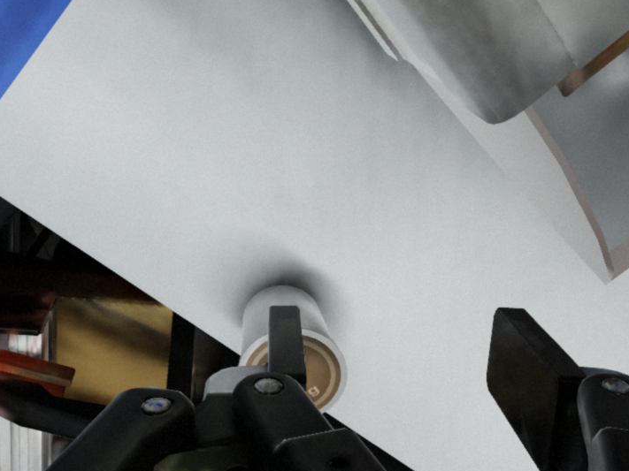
1. Which one is more distant from the lens: the spot at pixel (x=505, y=69) or the spot at pixel (x=484, y=315)?
the spot at pixel (x=484, y=315)
2. From where this photo was taken, how far away is the spot at pixel (x=194, y=38)? (Unit: centimeters)
27.8cm
3. What is the distance between the camera and the spot at pixel (x=291, y=354)? (Unit: centimeters)
13.8cm
4. What distance separates the spot at pixel (x=579, y=72) from the camera? (Unit: centimeters)
24.6cm
5. Can you tell how far the spot at pixel (x=403, y=455) is from the camera? (Unit: centimeters)
37.0cm
6. From this vantage point, how far off is the spot at pixel (x=479, y=399)? (Unit: centimeters)
36.1cm
